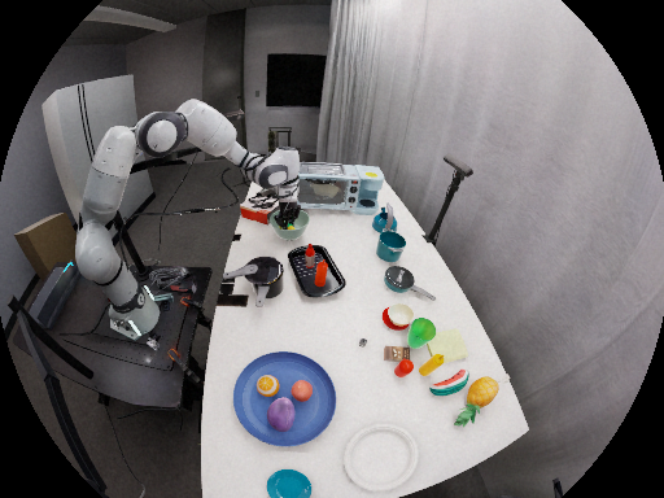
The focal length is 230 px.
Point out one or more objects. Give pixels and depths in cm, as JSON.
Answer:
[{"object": "small brown box", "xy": [405, 352], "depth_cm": 59.9}, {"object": "white plate", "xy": [387, 446], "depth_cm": 40.5}, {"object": "orange pineapple", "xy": [479, 391], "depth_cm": 45.5}, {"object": "light blue toaster oven", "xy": [332, 193], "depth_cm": 108.3}]

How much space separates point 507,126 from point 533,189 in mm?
318

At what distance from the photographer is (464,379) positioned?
50.0cm

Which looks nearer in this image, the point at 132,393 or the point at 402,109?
the point at 132,393

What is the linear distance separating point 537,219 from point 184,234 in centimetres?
278.8

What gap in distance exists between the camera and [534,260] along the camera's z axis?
2.166ft

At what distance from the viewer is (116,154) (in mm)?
320

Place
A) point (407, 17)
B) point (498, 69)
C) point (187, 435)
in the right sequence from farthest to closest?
point (407, 17) > point (187, 435) > point (498, 69)

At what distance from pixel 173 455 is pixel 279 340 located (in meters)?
1.13

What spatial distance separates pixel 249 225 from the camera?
3.397 ft

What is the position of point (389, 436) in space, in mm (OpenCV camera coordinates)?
(140, 456, 426)

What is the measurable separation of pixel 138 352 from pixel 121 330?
0.10 meters

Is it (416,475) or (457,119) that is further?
(457,119)

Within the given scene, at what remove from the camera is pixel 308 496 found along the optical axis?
0.30m

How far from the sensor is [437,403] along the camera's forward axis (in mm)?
490

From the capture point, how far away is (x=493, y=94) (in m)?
0.72

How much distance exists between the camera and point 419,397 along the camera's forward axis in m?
0.51

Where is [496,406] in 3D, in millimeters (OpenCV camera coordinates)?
(488, 469, 459)
